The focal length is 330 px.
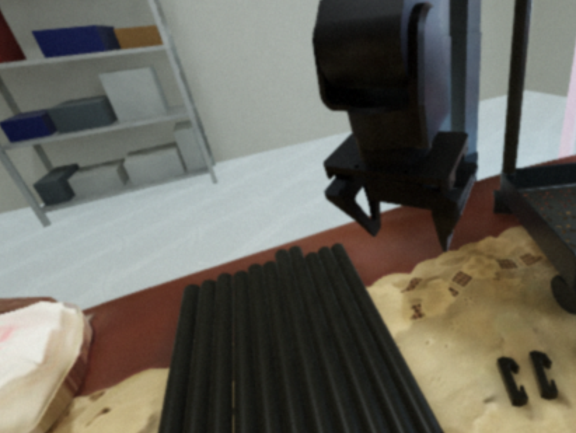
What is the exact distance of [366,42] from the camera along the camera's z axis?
0.573 ft

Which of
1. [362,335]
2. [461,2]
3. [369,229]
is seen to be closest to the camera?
[362,335]

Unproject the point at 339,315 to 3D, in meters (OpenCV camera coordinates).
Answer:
(0.055, 0.092, 0.315)

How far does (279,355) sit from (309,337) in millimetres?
28

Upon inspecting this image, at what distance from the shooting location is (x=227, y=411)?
10.90 inches

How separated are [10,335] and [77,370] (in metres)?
0.061

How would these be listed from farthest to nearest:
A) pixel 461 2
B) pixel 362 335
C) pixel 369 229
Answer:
1. pixel 461 2
2. pixel 369 229
3. pixel 362 335

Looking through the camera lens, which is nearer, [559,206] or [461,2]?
[559,206]

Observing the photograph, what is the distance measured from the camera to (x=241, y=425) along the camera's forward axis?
0.261 metres

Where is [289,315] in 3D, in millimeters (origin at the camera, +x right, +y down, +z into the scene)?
(11, 93, 336)

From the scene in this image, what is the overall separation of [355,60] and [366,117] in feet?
0.111

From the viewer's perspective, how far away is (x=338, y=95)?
22.6 cm

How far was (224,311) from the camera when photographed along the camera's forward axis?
1.197 ft

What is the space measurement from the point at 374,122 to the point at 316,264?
0.219 meters

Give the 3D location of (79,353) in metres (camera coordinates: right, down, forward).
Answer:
(-0.171, 0.120, 0.378)

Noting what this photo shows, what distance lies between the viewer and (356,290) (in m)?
0.334

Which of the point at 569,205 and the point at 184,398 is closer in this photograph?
the point at 184,398

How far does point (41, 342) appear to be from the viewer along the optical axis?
1.205 ft

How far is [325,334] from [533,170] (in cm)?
32.5

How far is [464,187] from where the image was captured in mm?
215

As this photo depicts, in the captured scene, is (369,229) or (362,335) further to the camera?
(369,229)

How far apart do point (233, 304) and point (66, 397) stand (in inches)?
5.37

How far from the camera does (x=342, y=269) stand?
14.54 inches
